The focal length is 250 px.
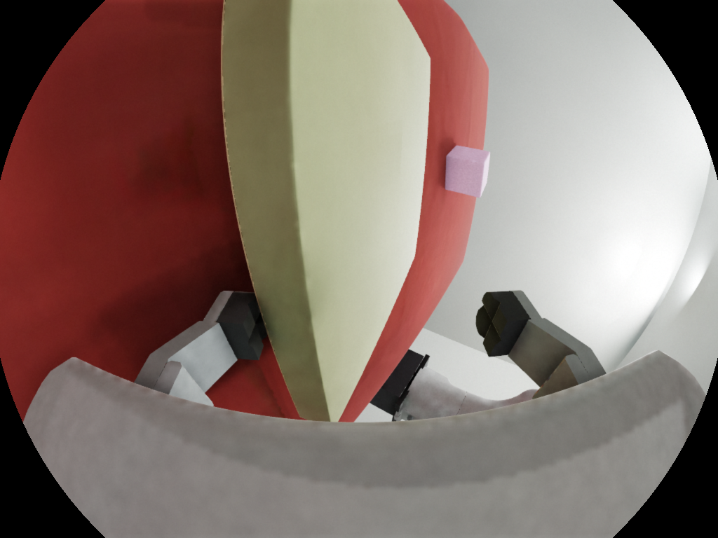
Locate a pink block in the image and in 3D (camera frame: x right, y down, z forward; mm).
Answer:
(475,173), at (166, -137, 321)

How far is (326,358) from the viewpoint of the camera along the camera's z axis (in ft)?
0.281

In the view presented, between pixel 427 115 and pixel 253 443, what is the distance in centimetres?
23.5

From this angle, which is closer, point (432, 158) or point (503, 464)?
point (503, 464)

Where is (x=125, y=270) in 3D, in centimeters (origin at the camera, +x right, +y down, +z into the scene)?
(-8.7, 0.1, 6.7)

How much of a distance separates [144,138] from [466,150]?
1.291ft

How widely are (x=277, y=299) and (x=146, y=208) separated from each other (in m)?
0.062

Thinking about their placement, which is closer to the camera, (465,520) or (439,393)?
(465,520)

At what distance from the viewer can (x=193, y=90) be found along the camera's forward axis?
65 millimetres

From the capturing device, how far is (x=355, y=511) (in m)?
0.024

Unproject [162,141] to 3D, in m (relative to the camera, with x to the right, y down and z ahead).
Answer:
(-0.071, -0.046, 0.064)

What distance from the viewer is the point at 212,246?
0.326 feet

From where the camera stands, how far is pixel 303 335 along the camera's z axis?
0.075 m

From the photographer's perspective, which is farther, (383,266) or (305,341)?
(383,266)

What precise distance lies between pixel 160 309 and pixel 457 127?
1.411 ft

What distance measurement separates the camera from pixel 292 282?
2.51 inches

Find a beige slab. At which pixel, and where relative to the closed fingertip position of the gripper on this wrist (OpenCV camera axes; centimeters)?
(313,99), offset (-1.5, -4.9, -4.2)

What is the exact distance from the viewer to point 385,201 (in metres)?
0.114

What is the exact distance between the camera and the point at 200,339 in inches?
2.40
